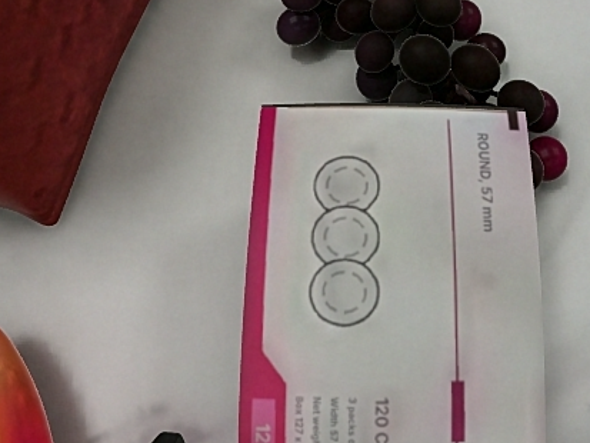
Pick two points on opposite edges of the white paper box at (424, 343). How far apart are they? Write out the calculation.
True span ≈ 7.6 cm
Edge pixels: (241, 343), (543, 343)
Span in pixels = 543 − 241 = 302 px
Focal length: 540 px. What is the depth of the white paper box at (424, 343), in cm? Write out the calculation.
Depth = focal length × true span / span in pixels = 540 × 7.6 / 302 = 13.6 cm
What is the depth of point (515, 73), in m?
0.223
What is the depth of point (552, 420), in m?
0.188
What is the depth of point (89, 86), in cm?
20.2
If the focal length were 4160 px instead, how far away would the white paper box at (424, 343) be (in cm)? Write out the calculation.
Depth = focal length × true span / span in pixels = 4160 × 7.6 / 302 = 104.7 cm
